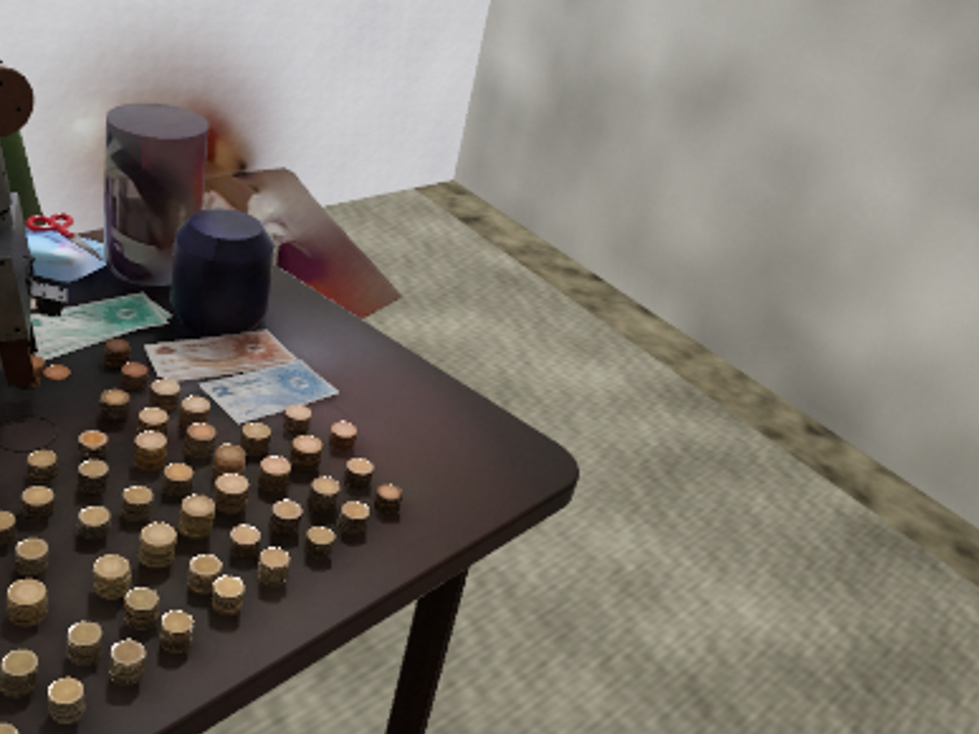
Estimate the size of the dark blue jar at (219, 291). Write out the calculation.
Real size ≈ 14.3 cm
Edges: (215, 336), (228, 210)
Apparent size = √((228 - 215)² + (336 - 210)²) = 127 px
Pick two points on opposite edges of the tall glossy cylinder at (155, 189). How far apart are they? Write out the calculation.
Real size ≈ 21.3 cm
Edges: (155, 103), (155, 285)
Apparent size = 285 - 103 = 182 px
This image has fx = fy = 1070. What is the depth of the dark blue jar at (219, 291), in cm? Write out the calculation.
Depth = focal length · real size / apparent size = 1070 · 14.3 / 127 = 120.5 cm
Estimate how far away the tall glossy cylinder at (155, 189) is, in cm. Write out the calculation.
Depth = focal length · real size / apparent size = 1070 · 21.3 / 182 = 125.2 cm
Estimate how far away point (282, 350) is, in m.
1.20
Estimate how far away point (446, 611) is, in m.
1.18
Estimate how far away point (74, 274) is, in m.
1.26
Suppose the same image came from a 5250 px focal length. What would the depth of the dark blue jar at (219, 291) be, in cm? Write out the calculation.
Depth = focal length · real size / apparent size = 5250 · 14.3 / 127 = 591.1 cm
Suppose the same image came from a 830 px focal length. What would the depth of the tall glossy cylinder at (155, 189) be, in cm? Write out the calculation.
Depth = focal length · real size / apparent size = 830 · 21.3 / 182 = 97.1 cm
